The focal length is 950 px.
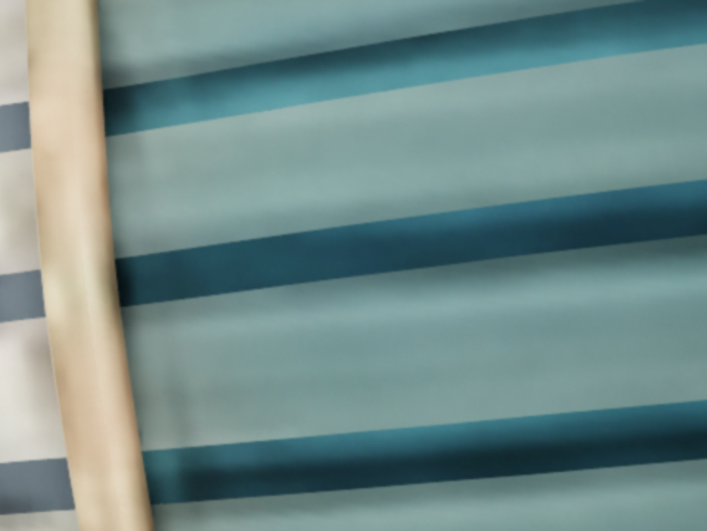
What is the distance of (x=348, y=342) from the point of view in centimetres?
12.6

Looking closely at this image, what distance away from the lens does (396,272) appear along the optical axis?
126mm

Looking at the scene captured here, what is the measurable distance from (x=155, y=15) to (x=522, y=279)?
0.207 feet

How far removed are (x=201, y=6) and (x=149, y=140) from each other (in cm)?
2.0

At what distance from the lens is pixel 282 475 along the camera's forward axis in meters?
0.128

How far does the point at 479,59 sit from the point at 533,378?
0.042m

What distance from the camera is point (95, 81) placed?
0.437 ft

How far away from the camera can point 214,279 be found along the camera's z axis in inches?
5.09

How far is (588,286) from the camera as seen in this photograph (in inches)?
4.83

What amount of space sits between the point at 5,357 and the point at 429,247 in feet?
0.205

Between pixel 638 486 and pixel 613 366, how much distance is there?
1.6cm

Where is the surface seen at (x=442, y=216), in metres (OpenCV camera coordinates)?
(0.012, -0.006, 0.125)

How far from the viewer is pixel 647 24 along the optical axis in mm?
124

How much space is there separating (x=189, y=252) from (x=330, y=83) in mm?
30

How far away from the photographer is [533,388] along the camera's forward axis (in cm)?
12.4

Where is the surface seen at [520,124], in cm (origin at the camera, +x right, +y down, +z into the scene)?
(2.2, -1.8, 12.4)

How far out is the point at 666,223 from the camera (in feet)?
0.400

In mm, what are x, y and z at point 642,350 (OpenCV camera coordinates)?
(37, 11, 122)
